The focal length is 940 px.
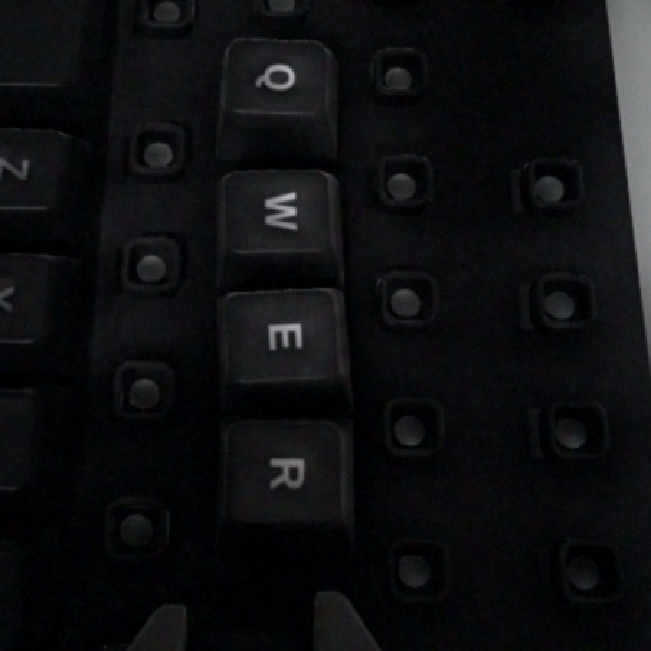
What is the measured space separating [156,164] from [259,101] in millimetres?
21

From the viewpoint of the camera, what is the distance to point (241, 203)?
130 millimetres

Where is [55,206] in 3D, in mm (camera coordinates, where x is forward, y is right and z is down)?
(128, -37, -16)

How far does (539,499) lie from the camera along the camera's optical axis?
5.26 inches

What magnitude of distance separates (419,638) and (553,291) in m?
0.054

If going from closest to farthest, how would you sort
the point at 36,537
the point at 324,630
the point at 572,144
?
the point at 324,630 < the point at 36,537 < the point at 572,144

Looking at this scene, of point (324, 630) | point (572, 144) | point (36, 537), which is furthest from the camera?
point (572, 144)

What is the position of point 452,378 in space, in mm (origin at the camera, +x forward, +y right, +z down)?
(138, 18, 8)

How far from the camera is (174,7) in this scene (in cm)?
15.4

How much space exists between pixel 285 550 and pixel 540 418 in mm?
41

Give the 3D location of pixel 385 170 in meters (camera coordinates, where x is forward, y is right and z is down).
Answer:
(0.147, 0.009, -0.024)

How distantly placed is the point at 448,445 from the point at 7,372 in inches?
2.45

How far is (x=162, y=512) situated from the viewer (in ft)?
0.415

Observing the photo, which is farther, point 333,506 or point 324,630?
point 333,506

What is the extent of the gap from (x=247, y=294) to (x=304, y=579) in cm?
3.9

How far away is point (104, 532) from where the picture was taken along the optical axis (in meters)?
0.125

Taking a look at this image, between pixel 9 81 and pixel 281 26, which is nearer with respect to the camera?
pixel 9 81

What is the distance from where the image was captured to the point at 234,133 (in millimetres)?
137

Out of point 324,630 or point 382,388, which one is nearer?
point 324,630

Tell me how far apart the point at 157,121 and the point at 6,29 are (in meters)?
0.026

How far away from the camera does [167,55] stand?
0.500ft

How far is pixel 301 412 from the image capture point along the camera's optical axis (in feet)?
0.423

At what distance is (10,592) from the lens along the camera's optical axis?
0.112 metres
